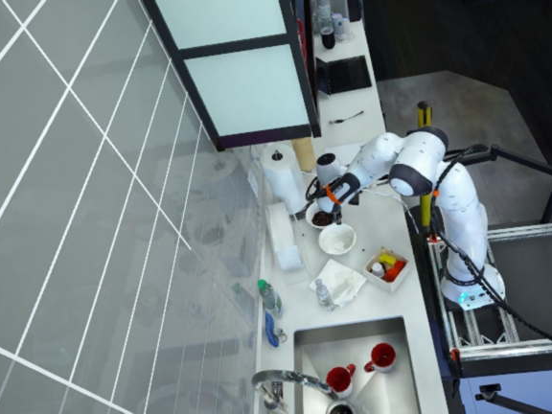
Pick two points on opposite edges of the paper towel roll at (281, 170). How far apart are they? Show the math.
Real size ≈ 31.8 cm
Edges: (272, 144), (296, 212)
Size in the image = √((296 − 272)² + (212 − 144)²) = 72 px
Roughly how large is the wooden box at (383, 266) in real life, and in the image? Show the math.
Real size ≈ 14.3 cm
Edges: (371, 258), (402, 279)
Size in the image = √((402 − 371)² + (279 − 258)²) = 37 px
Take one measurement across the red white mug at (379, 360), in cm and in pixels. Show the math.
Real size ≈ 10.6 cm
Edges: (379, 371), (381, 343)
Size in the image = √((381 − 379)² + (371 − 343)²) = 28 px
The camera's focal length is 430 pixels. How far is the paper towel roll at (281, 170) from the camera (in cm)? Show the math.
Distance from the camera = focal length × real size ÷ size in the image = 430 × 31.8 ÷ 72 = 189.9 cm
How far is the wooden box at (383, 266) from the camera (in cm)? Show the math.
Distance from the camera = focal length × real size ÷ size in the image = 430 × 14.3 ÷ 37 = 166.2 cm
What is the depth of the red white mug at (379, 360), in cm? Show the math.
Distance from the camera = focal length × real size ÷ size in the image = 430 × 10.6 ÷ 28 = 162.8 cm
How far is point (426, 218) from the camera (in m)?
2.725
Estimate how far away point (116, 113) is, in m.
0.822
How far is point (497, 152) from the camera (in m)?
1.646
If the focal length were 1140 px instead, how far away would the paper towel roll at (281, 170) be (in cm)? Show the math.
Distance from the camera = focal length × real size ÷ size in the image = 1140 × 31.8 ÷ 72 = 503.5 cm
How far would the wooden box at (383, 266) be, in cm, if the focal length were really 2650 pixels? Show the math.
Distance from the camera = focal length × real size ÷ size in the image = 2650 × 14.3 ÷ 37 = 1024.2 cm
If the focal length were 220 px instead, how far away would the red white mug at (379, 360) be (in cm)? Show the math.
Distance from the camera = focal length × real size ÷ size in the image = 220 × 10.6 ÷ 28 = 83.3 cm
